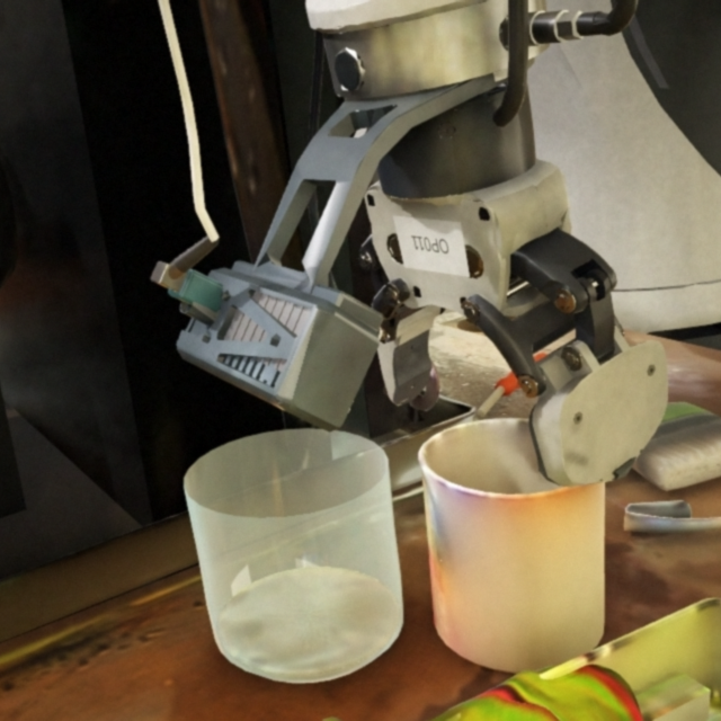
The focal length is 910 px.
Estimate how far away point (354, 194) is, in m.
0.272
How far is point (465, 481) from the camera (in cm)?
41.9
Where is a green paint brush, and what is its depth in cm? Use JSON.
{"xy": [699, 456], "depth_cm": 50.5}
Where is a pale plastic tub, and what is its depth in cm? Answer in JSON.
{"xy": [290, 507], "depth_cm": 45.0}
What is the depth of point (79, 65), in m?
0.428
